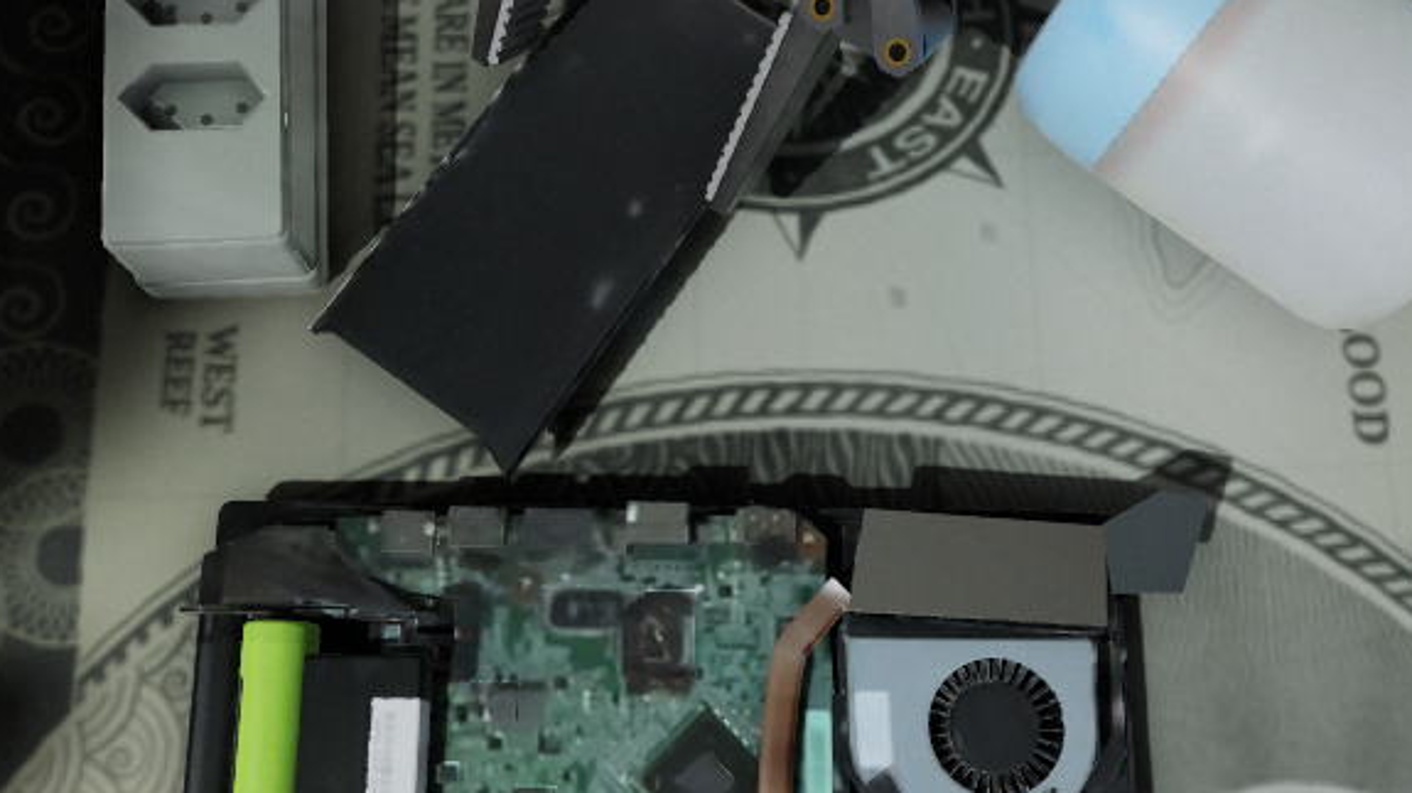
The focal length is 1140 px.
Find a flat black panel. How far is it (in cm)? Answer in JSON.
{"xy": [467, 303], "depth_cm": 30.7}
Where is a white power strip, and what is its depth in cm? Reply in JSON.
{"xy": [254, 92], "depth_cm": 31.0}
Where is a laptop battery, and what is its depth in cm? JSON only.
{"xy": [337, 779], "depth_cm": 27.5}
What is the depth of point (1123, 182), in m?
0.31
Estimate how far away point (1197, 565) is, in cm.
32.2
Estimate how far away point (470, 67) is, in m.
0.34
